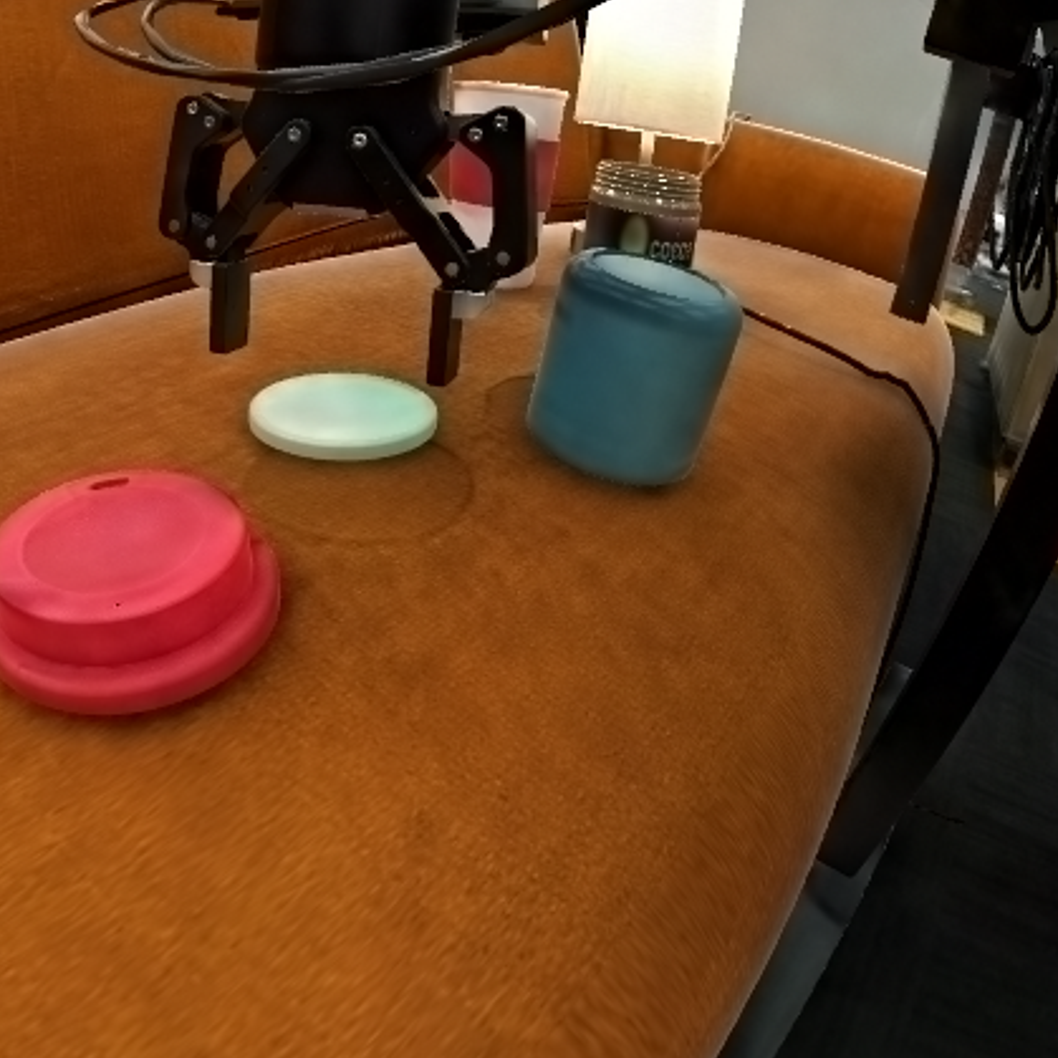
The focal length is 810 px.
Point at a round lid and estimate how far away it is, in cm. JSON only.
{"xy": [362, 420], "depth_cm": 34.5}
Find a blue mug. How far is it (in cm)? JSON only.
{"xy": [604, 415], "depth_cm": 33.3}
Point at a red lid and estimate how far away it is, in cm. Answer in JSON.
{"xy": [170, 587], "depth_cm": 19.6}
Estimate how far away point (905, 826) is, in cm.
71.4
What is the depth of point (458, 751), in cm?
20.8
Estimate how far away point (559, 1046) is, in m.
0.151
